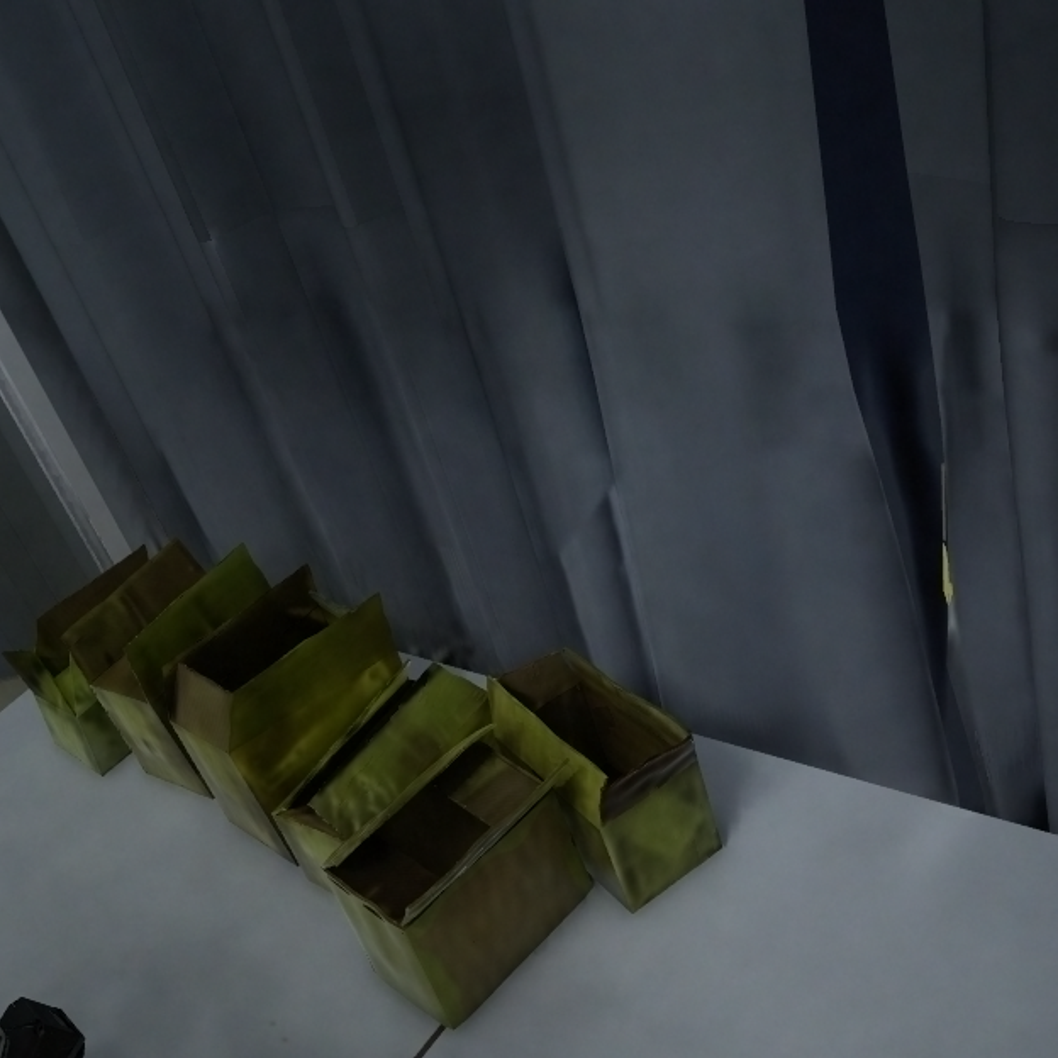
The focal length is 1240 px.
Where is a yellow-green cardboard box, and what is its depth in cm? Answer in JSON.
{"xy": [445, 918], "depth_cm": 77.3}
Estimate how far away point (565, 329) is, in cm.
83.8
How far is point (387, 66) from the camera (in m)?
0.787
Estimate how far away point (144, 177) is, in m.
1.107
